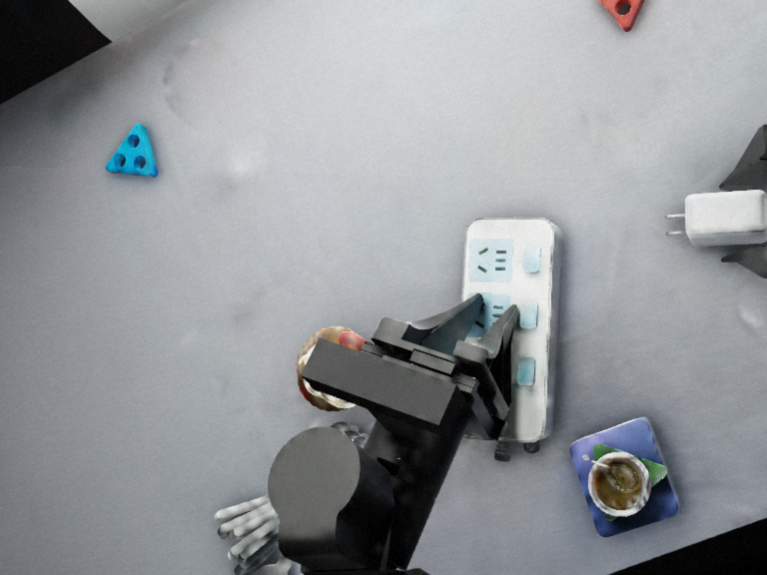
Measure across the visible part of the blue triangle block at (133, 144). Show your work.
Physical span ≈ 4.7 cm
Edges: (130, 174), (136, 123)
Apparent span = √((136 - 130)² + (174 - 123)²) = 51 px
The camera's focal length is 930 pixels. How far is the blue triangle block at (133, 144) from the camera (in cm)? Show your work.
Depth = focal length · physical span / apparent span = 930 · 4.7 / 51 = 85.7 cm
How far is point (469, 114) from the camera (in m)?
0.765
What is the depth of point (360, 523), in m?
0.525
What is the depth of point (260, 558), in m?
0.760
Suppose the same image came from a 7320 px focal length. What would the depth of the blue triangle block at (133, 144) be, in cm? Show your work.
Depth = focal length · physical span / apparent span = 7320 · 4.7 / 51 = 674.6 cm
